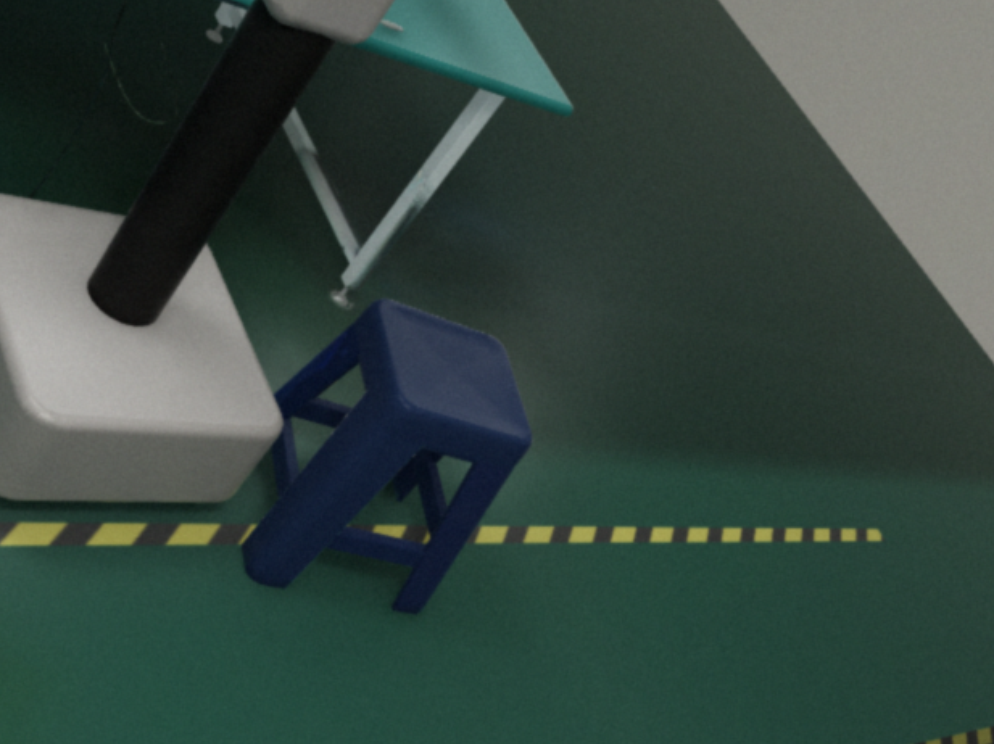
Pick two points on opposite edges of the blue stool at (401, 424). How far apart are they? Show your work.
True span ≈ 46.6 cm
Edge pixels: (373, 558), (426, 312)
Span in the image = √((426 - 373)² + (558 - 312)²) = 252 px
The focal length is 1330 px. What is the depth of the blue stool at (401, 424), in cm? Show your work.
Depth = focal length × true span / span in the image = 1330 × 46.6 / 252 = 245.9 cm
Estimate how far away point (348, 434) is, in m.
2.316
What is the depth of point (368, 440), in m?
2.280
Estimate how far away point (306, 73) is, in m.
1.979
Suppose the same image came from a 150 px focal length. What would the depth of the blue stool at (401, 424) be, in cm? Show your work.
Depth = focal length × true span / span in the image = 150 × 46.6 / 252 = 27.7 cm
